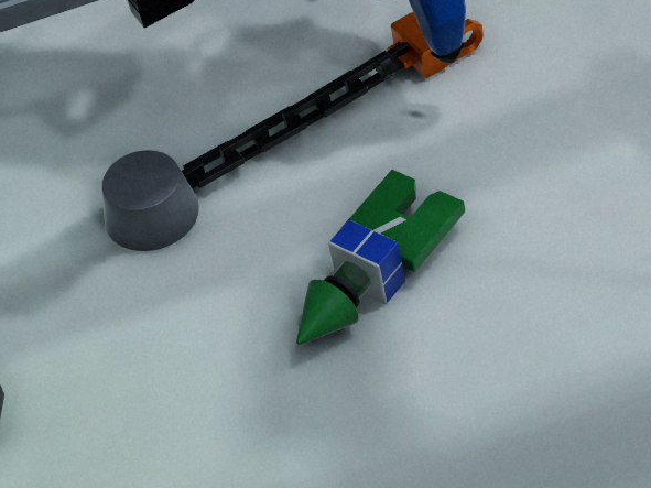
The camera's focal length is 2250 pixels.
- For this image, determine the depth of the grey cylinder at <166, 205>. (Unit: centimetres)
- 81.7 cm, roughly.
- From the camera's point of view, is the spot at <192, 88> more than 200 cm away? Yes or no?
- No.
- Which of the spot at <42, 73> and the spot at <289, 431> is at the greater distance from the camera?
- The spot at <42, 73>, it's more distant.
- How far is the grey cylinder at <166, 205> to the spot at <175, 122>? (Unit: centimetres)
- The distance is about 6.0 cm.
